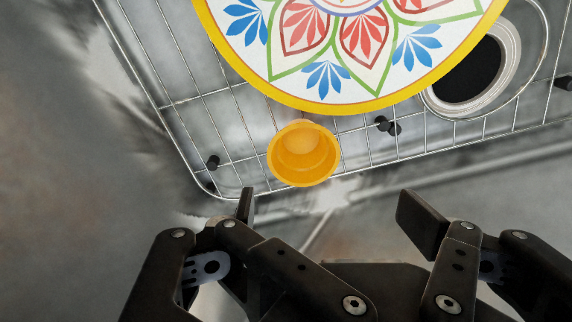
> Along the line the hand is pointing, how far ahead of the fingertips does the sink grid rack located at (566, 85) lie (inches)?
Around 5.3 in.
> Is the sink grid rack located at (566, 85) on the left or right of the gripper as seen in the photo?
Right.
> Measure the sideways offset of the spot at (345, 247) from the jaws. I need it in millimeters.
Right by 45 mm.
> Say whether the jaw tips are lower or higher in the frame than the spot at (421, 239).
Higher.
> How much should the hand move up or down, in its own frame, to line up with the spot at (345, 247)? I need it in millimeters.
Down by 106 mm.
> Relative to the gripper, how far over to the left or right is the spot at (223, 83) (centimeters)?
Left by 8.6 cm.
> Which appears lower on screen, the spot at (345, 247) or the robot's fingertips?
The spot at (345, 247).
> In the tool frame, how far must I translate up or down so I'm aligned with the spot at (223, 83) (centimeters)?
Up by 6.0 cm.
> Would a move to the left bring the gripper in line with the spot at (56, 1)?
Yes.
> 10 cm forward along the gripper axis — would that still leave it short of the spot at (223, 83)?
Yes.
